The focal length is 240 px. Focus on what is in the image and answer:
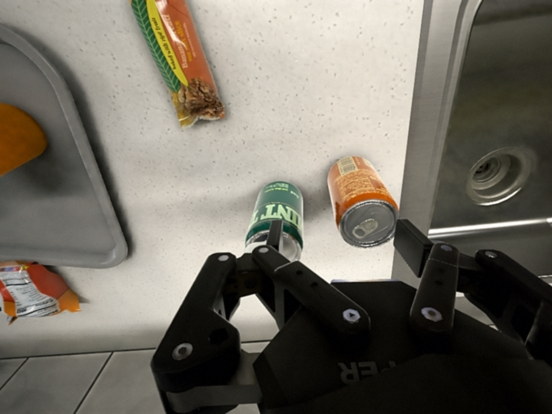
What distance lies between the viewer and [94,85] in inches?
10.57

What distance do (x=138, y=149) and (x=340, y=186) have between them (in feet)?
0.782

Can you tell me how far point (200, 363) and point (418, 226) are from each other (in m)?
0.333

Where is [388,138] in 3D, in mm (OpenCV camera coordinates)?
(132, -78, 260)

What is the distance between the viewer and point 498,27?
0.285 meters

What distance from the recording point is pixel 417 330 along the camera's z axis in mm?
69

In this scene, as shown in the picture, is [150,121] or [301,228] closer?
[301,228]

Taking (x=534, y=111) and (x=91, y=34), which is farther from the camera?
(x=534, y=111)

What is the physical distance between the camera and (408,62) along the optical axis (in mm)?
220

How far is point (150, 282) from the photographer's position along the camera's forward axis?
1.429 ft

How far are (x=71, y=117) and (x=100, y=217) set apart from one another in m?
0.142

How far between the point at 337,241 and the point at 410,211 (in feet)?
0.360

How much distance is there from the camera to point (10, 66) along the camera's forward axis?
0.264m

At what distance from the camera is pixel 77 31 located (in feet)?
0.800

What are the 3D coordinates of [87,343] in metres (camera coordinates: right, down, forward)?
(-0.397, 0.294, 0.565)

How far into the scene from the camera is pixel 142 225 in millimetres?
366

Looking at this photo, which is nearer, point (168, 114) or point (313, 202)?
point (168, 114)

